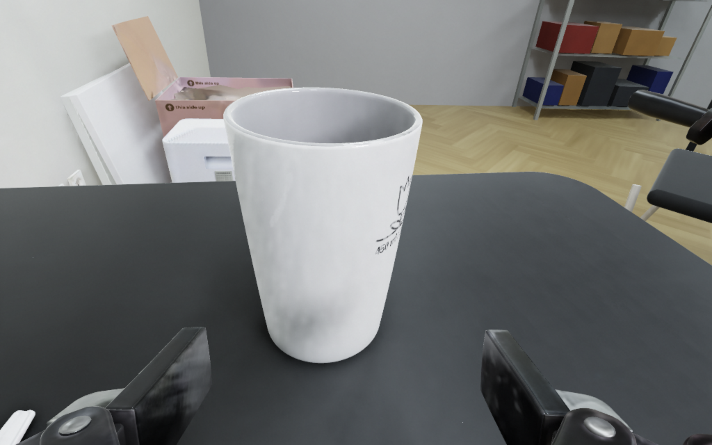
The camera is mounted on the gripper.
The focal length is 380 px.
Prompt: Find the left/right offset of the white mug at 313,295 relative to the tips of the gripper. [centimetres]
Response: Seen from the wrist camera, the white mug is offset from the fingertips by 1.5 centimeters left.

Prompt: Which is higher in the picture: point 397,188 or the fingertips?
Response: In the picture, point 397,188 appears higher than the fingertips.

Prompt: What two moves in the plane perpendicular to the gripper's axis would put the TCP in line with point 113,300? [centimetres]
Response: In the end effector's frame, pointing the fingers straight at point 113,300 calls for a shift of 14.8 centimeters left and 3.1 centimeters down.

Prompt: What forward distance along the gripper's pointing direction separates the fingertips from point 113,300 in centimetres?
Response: The forward distance from the fingertips along the gripper's pointing direction to point 113,300 is 10.2 centimeters.

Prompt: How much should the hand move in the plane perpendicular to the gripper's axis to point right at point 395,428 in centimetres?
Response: Aligning the claw with point 395,428 in the tool frame takes 2.3 centimeters right and 6.5 centimeters down.

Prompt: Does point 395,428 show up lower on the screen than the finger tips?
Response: Yes.

